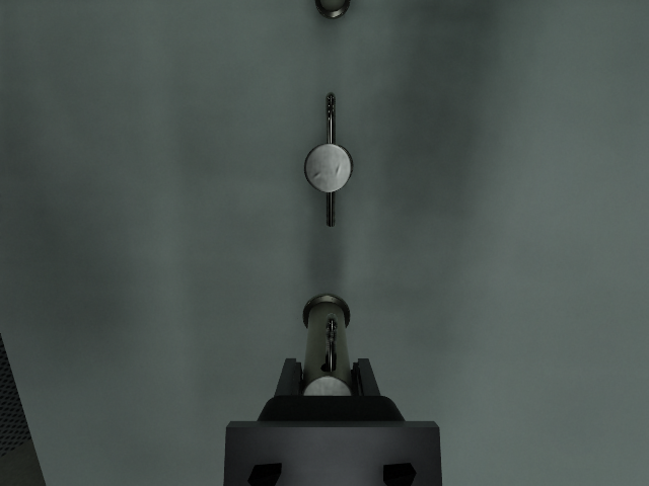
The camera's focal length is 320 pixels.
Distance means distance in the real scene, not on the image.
- Euclidean distance the spot at pixel (233, 105) to the spot at pixel (573, 29): 189 millimetres
- the spot at pixel (133, 171) depth from viewpoint: 197 millimetres
- the spot at pixel (305, 188) observed depth: 195 millimetres
- estimated 3D distance, the spot at pixel (610, 31) to the spot at pixel (305, 188): 184 millimetres
- the spot at pixel (187, 165) range from camera: 194 millimetres
- distance camera to the spot at pixel (148, 46): 179 millimetres
- the spot at pixel (233, 105) z distance from camera: 185 millimetres
- range to the spot at pixel (610, 31): 168 millimetres
